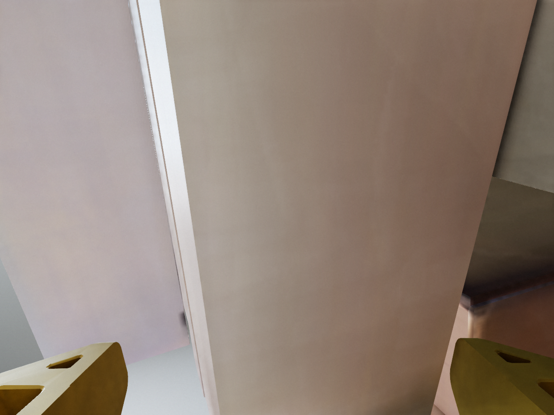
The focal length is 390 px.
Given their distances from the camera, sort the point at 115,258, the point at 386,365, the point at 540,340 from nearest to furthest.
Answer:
the point at 386,365
the point at 115,258
the point at 540,340

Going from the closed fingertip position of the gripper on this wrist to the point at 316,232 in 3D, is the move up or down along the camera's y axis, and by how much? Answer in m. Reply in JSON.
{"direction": "up", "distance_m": 0.031}

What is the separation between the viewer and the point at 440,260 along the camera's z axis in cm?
6.9

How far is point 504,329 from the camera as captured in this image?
189 millimetres

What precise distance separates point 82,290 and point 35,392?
8.0 cm

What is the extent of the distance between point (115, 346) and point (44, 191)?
64 millimetres

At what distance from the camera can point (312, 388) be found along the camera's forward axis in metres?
0.072

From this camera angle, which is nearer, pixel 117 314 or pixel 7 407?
pixel 7 407

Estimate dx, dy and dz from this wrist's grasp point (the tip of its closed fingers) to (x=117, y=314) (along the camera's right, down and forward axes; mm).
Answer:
(-66, 8, 62)

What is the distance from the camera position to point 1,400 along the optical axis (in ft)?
0.232

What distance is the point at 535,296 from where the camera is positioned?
191mm

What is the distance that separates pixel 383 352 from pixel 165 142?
0.056m

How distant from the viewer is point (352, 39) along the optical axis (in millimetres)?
45

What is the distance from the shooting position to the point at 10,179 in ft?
0.393

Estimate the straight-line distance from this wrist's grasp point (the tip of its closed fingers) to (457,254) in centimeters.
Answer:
4.6

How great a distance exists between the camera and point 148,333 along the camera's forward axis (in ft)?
0.540

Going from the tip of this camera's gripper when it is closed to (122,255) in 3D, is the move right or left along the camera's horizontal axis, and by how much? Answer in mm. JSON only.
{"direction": "left", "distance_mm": 61}

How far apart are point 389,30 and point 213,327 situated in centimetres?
4.6

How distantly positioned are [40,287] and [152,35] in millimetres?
124

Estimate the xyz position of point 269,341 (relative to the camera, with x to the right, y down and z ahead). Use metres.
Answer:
(-0.001, 0.022, 0.062)

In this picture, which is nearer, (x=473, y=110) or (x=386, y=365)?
(x=473, y=110)

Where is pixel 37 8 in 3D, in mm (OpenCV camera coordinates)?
(-65, -54, 105)

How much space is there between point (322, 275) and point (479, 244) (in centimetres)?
21.8

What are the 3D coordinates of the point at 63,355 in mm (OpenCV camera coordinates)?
(-45, 32, 82)

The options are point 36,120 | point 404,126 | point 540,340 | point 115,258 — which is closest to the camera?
point 404,126

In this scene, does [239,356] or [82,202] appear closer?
[239,356]

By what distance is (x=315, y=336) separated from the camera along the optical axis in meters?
0.066
